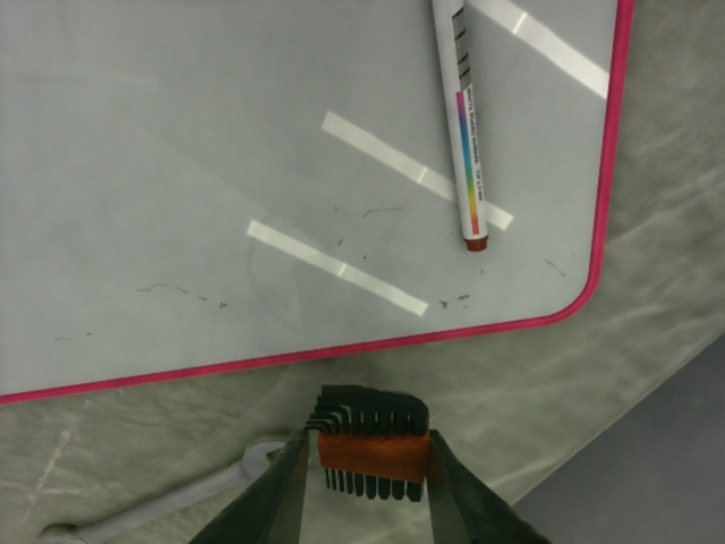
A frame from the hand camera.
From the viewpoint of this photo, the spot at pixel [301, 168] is 5.8 inches away.
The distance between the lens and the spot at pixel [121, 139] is 5.6 inches.
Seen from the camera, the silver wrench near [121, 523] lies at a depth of 9.3 inches.
